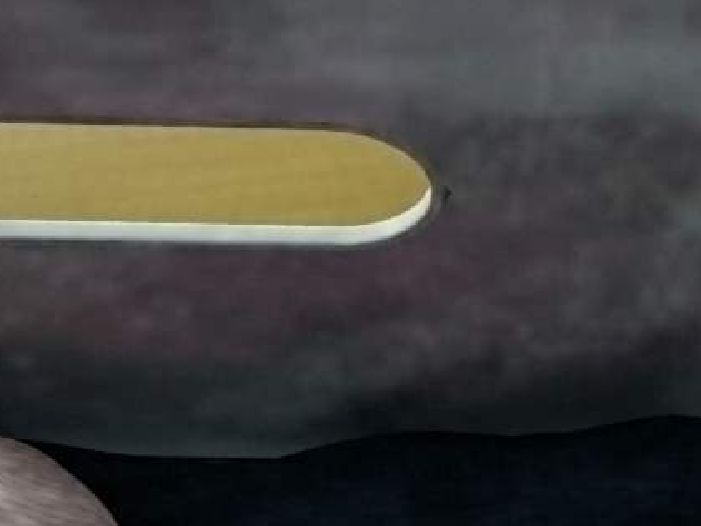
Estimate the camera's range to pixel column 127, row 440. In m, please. 0.26 meters.
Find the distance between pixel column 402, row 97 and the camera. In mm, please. 156 millimeters.
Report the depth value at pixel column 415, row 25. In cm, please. 14 centimeters.
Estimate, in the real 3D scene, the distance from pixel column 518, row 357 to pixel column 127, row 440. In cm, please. 9 centimeters.
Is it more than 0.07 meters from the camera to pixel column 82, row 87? Yep.
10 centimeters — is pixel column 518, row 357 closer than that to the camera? Nope.
